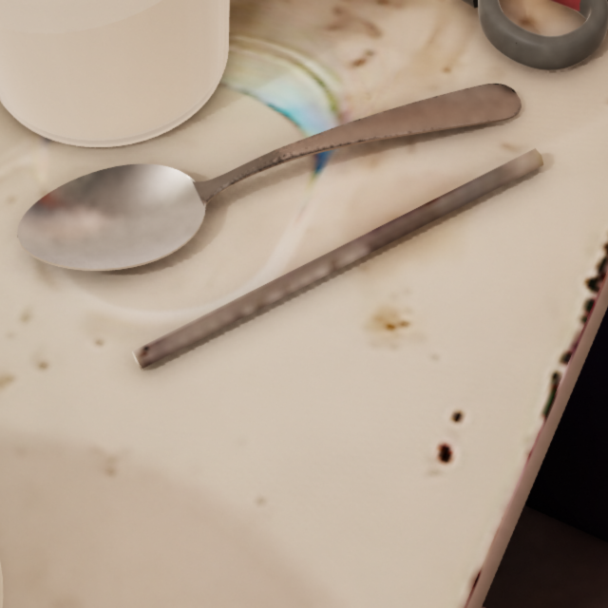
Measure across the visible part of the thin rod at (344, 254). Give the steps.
Real size ≈ 14.8 cm
Endpoints: (135, 360), (541, 156)
Size in the image = √((541 - 135)² + (360 - 156)²) = 454 px
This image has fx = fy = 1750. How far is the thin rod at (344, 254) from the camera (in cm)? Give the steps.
Distance = focal length × real size / size in the image = 1750 × 14.8 / 454 = 57.0 cm
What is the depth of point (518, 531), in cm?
136.3
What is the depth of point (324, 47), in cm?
61.1
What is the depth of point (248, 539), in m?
0.500
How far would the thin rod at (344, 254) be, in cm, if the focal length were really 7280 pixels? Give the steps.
Distance = focal length × real size / size in the image = 7280 × 14.8 / 454 = 237.3 cm
